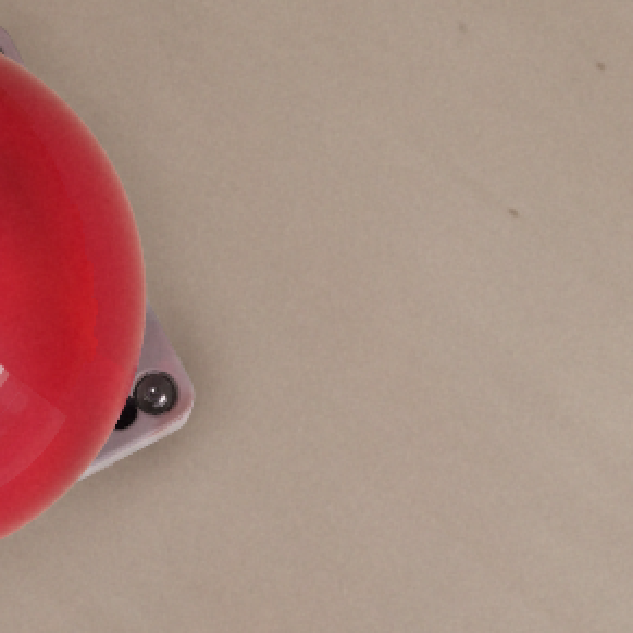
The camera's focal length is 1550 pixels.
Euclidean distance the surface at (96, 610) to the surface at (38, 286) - 0.084 m
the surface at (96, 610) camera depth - 0.288 m
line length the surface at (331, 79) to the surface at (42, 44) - 0.057 m
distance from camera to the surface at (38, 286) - 0.228 m
